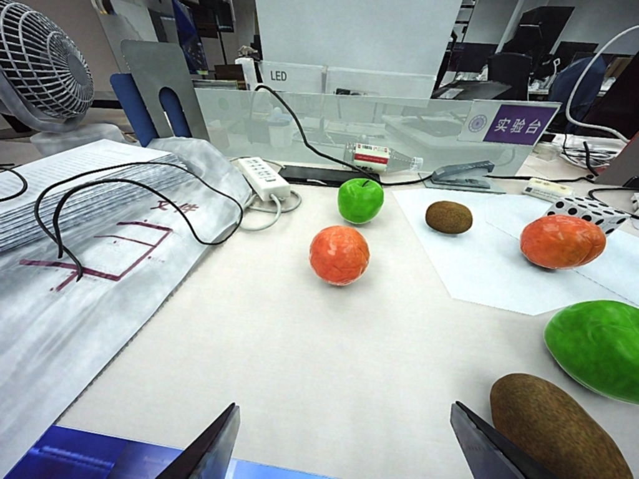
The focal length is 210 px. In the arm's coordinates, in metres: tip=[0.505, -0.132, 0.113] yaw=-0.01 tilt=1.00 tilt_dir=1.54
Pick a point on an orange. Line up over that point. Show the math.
Orange: pixel (588, 244)
Going straight down, the gripper lands at: (323, 445)
Offset right in the picture ≈ 0.327 m
Offset up in the picture ≈ 0.170 m
Picture right, in the arm's axes = (cos(yaw), sin(yaw)) = (cos(-0.01), sin(-0.01)) = (1.000, -0.010)
Picture up, in the arm's axes = (-sin(yaw), cos(yaw)) = (0.010, 1.000)
Move = offset right × picture right + offset up × picture up = 0.327 × (1.000, -0.010) + 0.170 × (0.010, 1.000) = (0.329, 0.167) m
New position = tip + move = (0.505, -0.132) + (0.329, 0.167) = (0.834, 0.035) m
Distance to move = √(0.329² + 0.167²) = 0.369 m
Lined up already (within 0.02 m)? 0.369 ≥ 0.02, so no
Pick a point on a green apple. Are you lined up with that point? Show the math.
Green apple: pixel (357, 208)
Going straight down, the gripper lands at: (323, 445)
Offset right in the picture ≈ 0.058 m
Offset up in the picture ≈ 0.269 m
Picture right, in the arm's axes = (cos(yaw), sin(yaw)) = (cos(-0.01), sin(-0.01)) = (1.000, -0.010)
Picture up, in the arm's axes = (-sin(yaw), cos(yaw)) = (0.010, 1.000)
Move = offset right × picture right + offset up × picture up = 0.058 × (1.000, -0.010) + 0.269 × (0.010, 1.000) = (0.061, 0.268) m
New position = tip + move = (0.505, -0.132) + (0.061, 0.268) = (0.566, 0.136) m
Distance to move = √(0.061² + 0.268²) = 0.275 m
Lined up (within 0.02 m)? 0.275 ≥ 0.02, so no
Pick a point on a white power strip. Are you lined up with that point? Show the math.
White power strip: pixel (268, 181)
Going straight down, the gripper lands at: (323, 445)
Offset right in the picture ≈ -0.103 m
Offset up in the picture ≈ 0.363 m
Picture right, in the arm's axes = (cos(yaw), sin(yaw)) = (cos(-0.01), sin(-0.01)) = (1.000, -0.010)
Picture up, in the arm's axes = (-sin(yaw), cos(yaw)) = (0.010, 1.000)
Move = offset right × picture right + offset up × picture up = -0.103 × (1.000, -0.010) + 0.363 × (0.010, 1.000) = (-0.099, 0.364) m
New position = tip + move = (0.505, -0.132) + (-0.099, 0.364) = (0.406, 0.232) m
Distance to move = √((-0.099)² + 0.364²) = 0.377 m
Lined up (within 0.02 m)? 0.377 ≥ 0.02, so no
